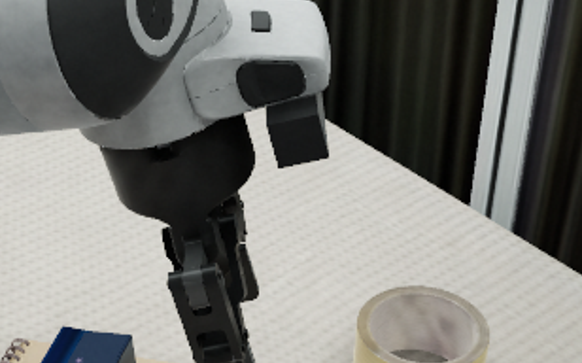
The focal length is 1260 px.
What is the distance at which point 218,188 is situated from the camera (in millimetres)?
623

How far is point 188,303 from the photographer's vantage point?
616mm

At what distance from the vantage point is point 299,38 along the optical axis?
1.959 ft

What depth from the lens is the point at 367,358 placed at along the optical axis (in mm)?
830

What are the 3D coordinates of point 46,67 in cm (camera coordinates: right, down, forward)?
(-9.0, -4.2, 46.4)

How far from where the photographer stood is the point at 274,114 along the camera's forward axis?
59.5 centimetres

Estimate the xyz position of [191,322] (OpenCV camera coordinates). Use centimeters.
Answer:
(-4.9, 7.0, 62.2)

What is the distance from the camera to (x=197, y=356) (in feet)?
2.080

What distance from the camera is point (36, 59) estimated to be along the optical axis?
463 mm

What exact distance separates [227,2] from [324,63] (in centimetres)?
6.7

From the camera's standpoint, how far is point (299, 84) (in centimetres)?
59.1

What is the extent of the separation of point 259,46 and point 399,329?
0.358 m

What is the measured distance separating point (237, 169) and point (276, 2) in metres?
0.085

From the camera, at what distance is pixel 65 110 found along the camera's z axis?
48.0 centimetres

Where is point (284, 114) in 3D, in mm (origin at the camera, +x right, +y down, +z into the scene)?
(-3, -32, 593)
